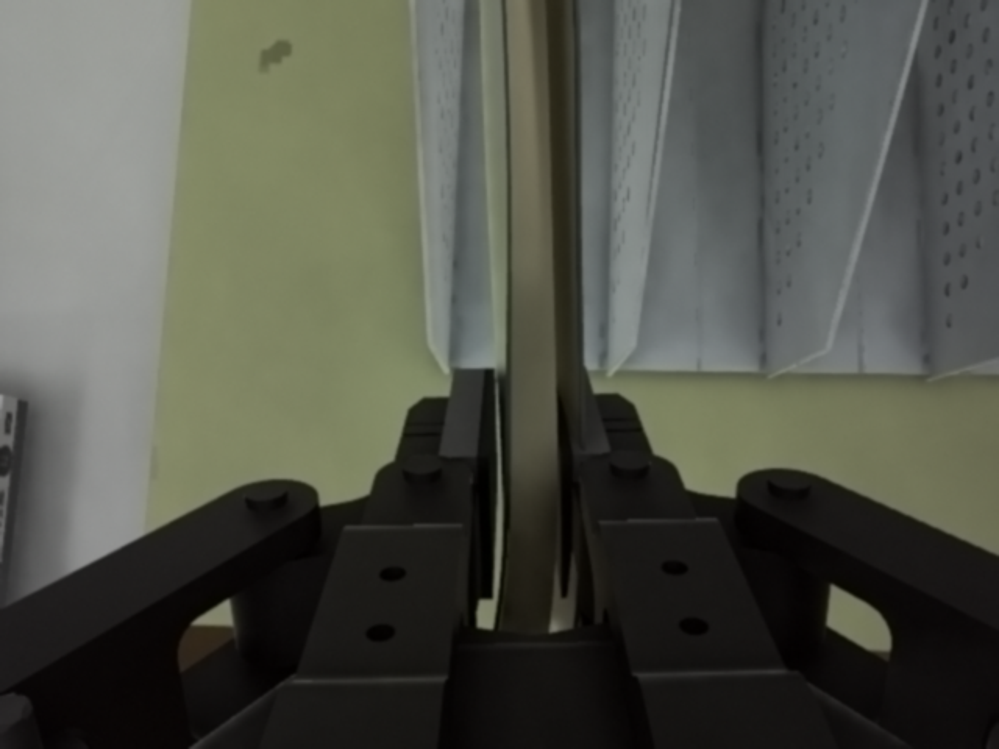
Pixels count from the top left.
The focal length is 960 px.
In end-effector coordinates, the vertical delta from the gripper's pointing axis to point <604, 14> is 0.064 metres up.
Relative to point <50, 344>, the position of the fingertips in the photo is lower.
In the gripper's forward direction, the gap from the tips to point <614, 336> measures 0.300 metres.
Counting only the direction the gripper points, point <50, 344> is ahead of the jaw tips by 0.345 metres.
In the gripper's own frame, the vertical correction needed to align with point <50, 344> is 0.101 metres down.
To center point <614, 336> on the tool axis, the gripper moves 0.052 metres right and 0.082 metres down.
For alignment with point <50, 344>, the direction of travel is left.
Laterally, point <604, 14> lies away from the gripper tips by 0.053 metres right.
